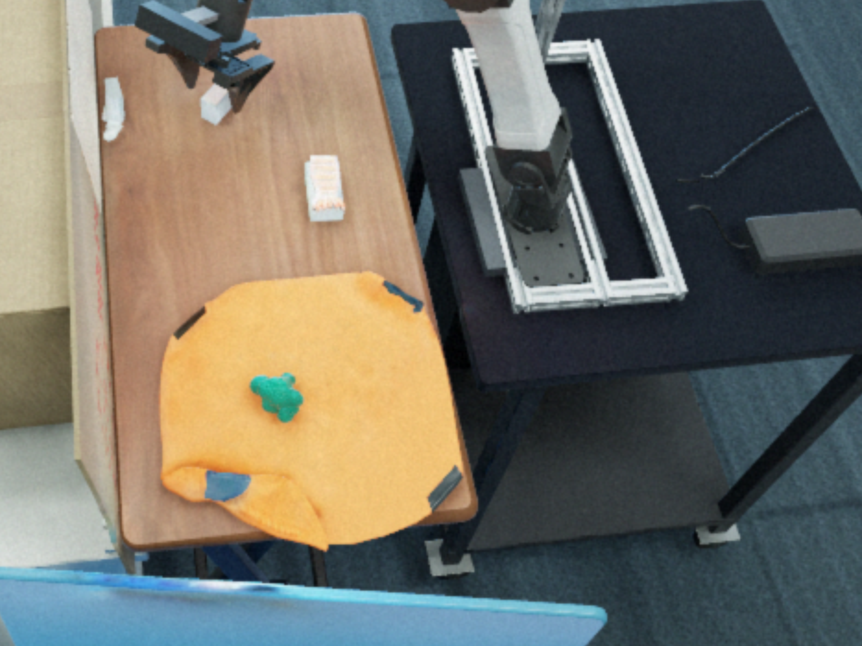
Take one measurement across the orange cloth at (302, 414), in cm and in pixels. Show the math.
Actual span ~ 29.1 cm
Endpoints: (160, 428), (451, 401)
Span in pixels = sqrt((451 - 160)**2 + (428 - 401)**2) = 292 px
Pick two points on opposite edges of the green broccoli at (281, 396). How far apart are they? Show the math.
Actual span ~ 4.5 cm
Endpoints: (268, 376), (293, 415)
Span in pixels = sqrt((293 - 268)**2 + (415 - 376)**2) = 46 px
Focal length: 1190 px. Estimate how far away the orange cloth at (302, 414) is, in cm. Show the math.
Depth = focal length * actual span / span in pixels = 1190 * 29.1 / 292 = 118.6 cm
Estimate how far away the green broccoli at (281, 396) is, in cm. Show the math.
Depth = focal length * actual span / span in pixels = 1190 * 4.5 / 46 = 116.4 cm
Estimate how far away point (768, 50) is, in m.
1.57
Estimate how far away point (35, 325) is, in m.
1.10
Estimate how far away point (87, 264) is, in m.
1.16
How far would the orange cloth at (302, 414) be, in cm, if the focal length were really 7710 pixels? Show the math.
Depth = focal length * actual span / span in pixels = 7710 * 29.1 / 292 = 768.4 cm
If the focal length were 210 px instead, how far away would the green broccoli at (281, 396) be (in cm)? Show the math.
Depth = focal length * actual span / span in pixels = 210 * 4.5 / 46 = 20.5 cm
